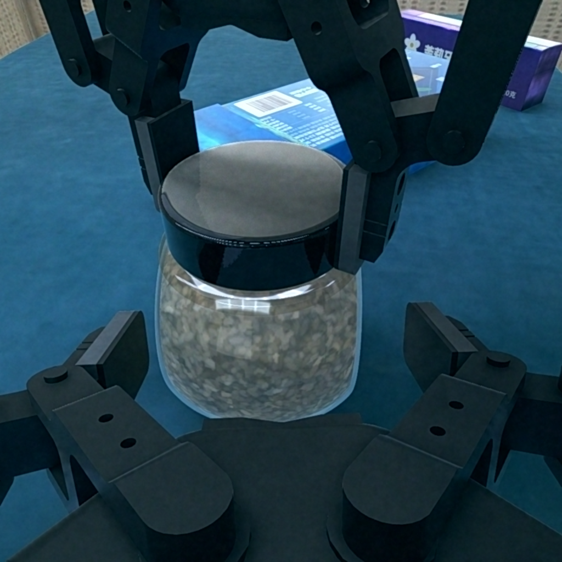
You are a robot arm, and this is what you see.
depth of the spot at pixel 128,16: 11.4 cm
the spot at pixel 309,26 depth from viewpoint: 9.4 cm
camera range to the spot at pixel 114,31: 11.9 cm
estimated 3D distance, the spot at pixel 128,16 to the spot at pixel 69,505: 11.6 cm
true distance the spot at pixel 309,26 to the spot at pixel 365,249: 6.4 cm
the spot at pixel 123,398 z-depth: 8.3 cm
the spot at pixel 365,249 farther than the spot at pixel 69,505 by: 4.5 cm
